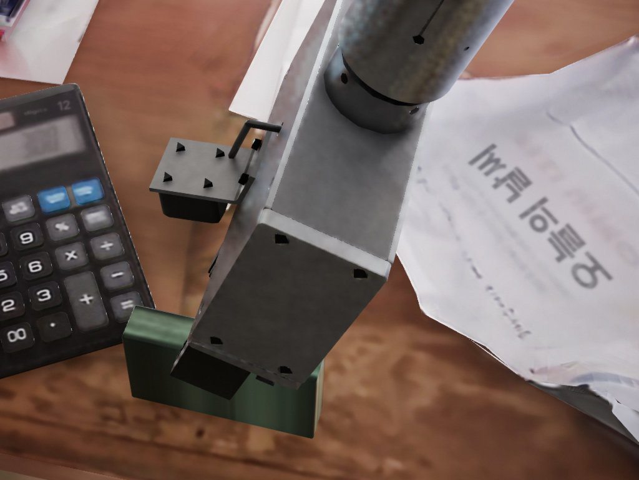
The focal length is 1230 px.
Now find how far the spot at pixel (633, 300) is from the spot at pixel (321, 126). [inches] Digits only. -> 12.5
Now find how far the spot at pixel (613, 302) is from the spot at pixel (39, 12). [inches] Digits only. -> 15.9
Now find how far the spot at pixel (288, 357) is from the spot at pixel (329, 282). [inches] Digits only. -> 1.9
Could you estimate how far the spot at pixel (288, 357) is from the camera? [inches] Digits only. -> 16.7
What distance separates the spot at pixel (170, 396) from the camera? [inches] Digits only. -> 23.9
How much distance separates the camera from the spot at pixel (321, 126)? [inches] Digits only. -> 15.8
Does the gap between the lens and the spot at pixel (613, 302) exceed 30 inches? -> No
